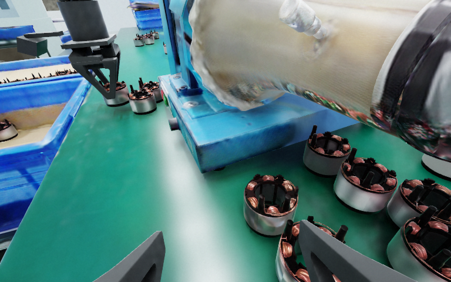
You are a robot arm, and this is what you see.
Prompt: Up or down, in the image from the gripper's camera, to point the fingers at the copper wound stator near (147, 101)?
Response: up

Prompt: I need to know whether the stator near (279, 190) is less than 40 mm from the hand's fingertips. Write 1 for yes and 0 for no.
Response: 0

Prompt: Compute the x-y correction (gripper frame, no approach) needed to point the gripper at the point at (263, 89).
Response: 43 mm right; 61 mm up

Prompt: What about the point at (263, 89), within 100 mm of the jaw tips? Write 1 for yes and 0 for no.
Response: 0

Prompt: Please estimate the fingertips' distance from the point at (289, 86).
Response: ~136 mm

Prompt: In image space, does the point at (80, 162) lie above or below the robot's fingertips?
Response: above

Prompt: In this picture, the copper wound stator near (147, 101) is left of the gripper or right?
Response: left

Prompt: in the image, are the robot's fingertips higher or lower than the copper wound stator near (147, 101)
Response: lower

